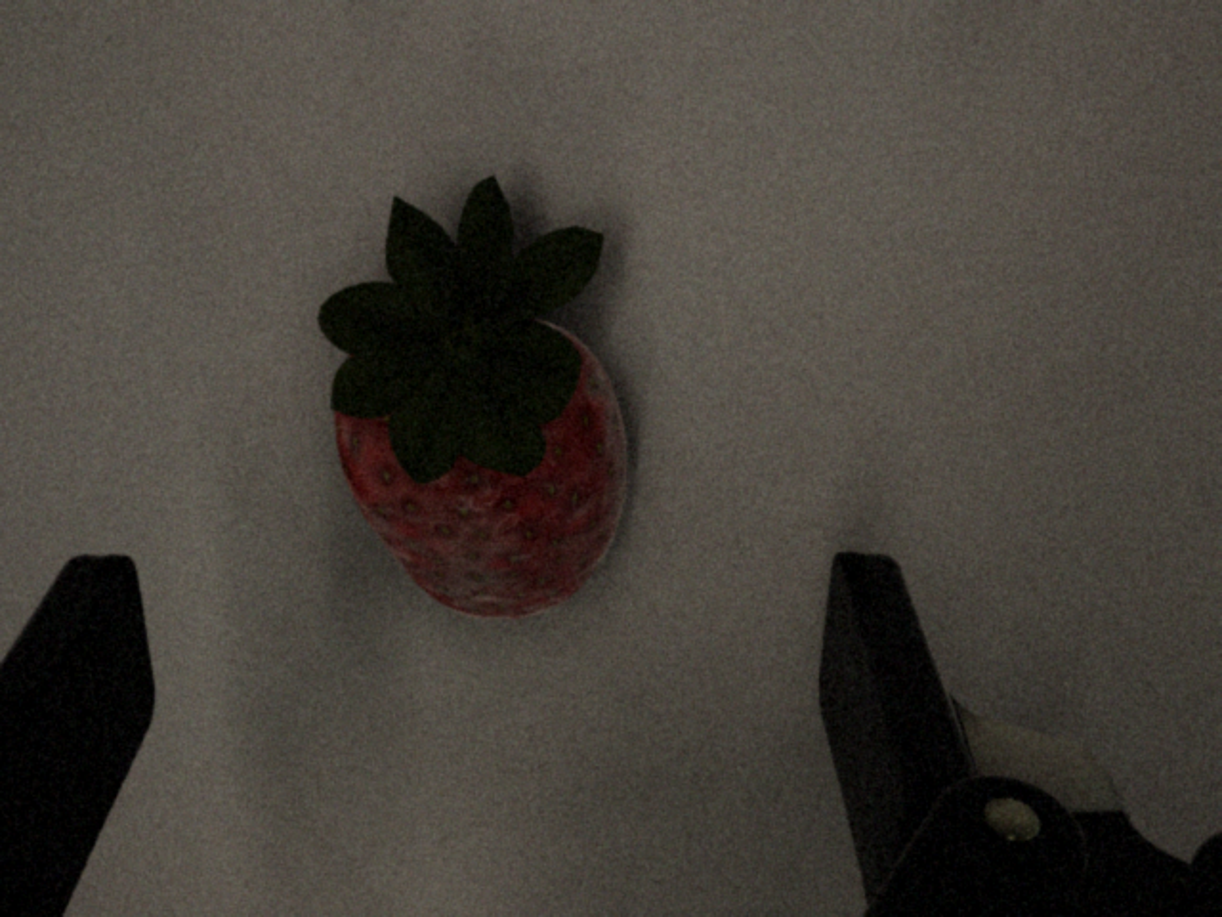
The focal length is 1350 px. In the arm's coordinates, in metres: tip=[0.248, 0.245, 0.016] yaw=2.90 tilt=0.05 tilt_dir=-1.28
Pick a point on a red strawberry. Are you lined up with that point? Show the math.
Red strawberry: at (487, 509)
Going straight down, the gripper lands at: (515, 466)
Error right in the picture ≈ -0.004 m
Error up in the picture ≈ -0.007 m
Picture right, in the arm's axes = (cos(yaw), sin(yaw)) = (cos(2.90), sin(2.90)) = (-0.971, 0.239)
Picture up, in the arm's axes = (-sin(yaw), cos(yaw)) = (-0.239, -0.971)
Move = error right * picture right + error up * picture up = -0.004 * (-0.971, 0.239) + (-0.007) * (-0.239, -0.971) = (0.006, 0.006) m
Goal = tip + move = (0.248, 0.245) + (0.006, 0.006) = (0.254, 0.251) m
Length of the move = sqrt(0.006^2 + 0.006^2) = 0.008 m
Lined up (within 0.02 m)? 0.008 < 0.02, so yes
